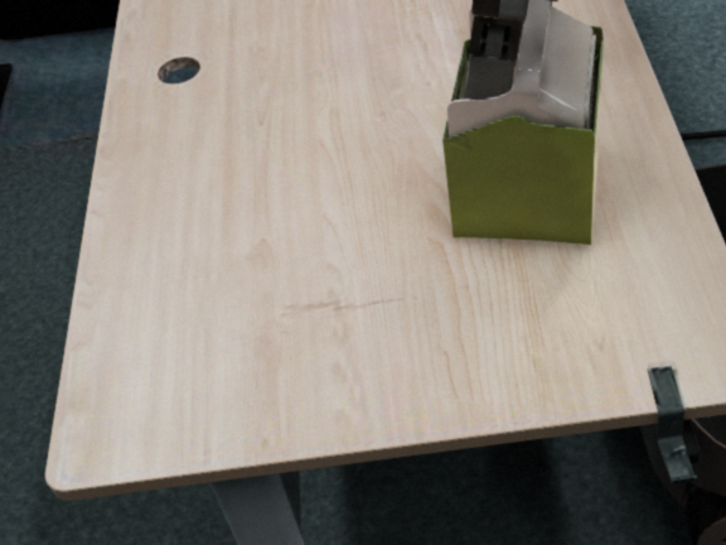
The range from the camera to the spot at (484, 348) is 0.91 m.
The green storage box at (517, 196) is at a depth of 0.94 m.
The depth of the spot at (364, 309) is 0.95 m.
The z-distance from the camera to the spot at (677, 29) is 2.15 m.
